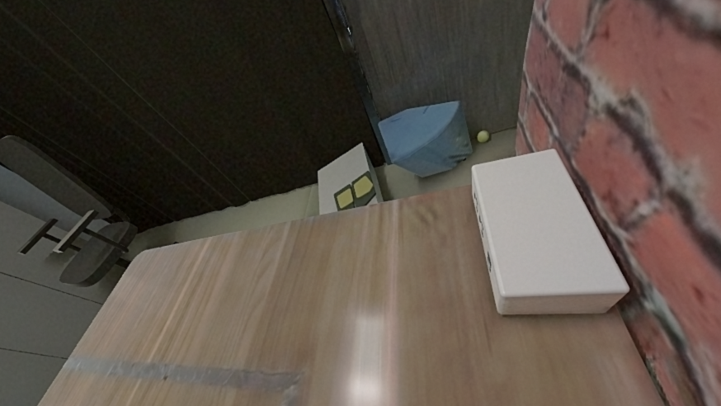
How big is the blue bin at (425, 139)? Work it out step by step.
Actual size: about 36.5 cm
Edge pixels: (417, 107), (436, 173)
Apparent size = sqrt((436 - 417)^2 + (173 - 107)^2) = 69 px
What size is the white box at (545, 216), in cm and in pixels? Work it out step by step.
Actual size: about 14.2 cm
Edge pixels: (532, 153), (566, 313)
Apparent size = sqrt((566 - 532)^2 + (313 - 153)^2) = 164 px
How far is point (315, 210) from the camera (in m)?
1.777
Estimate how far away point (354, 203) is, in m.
1.295
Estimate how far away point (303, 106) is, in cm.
143.5
